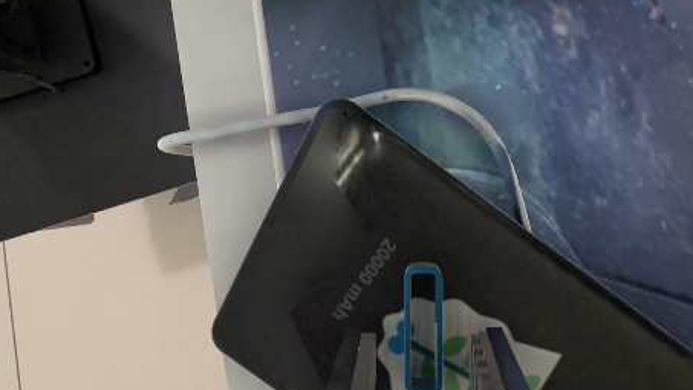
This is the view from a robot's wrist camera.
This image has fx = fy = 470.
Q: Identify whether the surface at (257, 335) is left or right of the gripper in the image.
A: left
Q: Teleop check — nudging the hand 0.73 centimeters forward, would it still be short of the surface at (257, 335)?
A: yes
